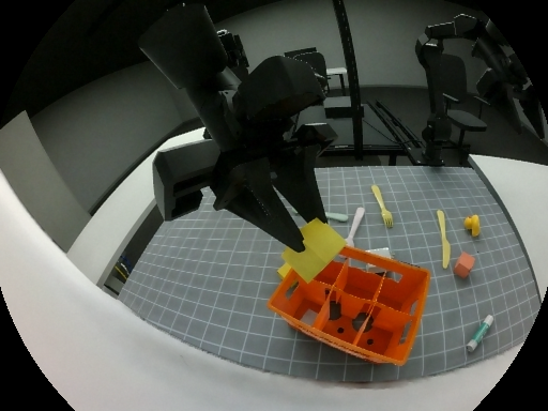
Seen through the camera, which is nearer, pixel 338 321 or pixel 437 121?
pixel 338 321

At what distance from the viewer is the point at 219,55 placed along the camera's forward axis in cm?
12.3

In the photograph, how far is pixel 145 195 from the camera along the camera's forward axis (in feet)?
2.85

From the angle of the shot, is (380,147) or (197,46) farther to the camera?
(380,147)

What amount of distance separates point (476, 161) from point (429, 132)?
1.086ft

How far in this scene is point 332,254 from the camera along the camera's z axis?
0.465ft

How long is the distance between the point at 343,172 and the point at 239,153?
1.795 ft

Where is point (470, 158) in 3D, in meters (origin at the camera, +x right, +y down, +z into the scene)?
(0.802, -0.190, 0.500)

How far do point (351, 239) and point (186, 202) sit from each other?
379 mm

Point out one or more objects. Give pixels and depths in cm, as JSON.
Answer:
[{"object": "yellow cube", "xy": [322, 236], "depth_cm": 15.3}, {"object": "yellow fork", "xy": [375, 187], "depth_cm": 51.7}, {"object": "orange cutlery holder", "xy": [396, 306], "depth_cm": 28.2}, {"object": "salmon cube", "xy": [466, 261], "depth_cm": 25.2}, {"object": "yellow knife", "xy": [446, 259], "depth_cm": 30.1}]

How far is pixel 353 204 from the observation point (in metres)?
0.50

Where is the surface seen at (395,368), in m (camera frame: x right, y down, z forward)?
(0.204, 0.274, 0.203)

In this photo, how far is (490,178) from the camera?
391 mm

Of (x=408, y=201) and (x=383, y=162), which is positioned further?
(x=383, y=162)

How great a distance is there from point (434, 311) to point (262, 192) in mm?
391

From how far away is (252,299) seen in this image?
0.38 meters

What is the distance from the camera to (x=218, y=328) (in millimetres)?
347

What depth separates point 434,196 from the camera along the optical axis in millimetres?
434
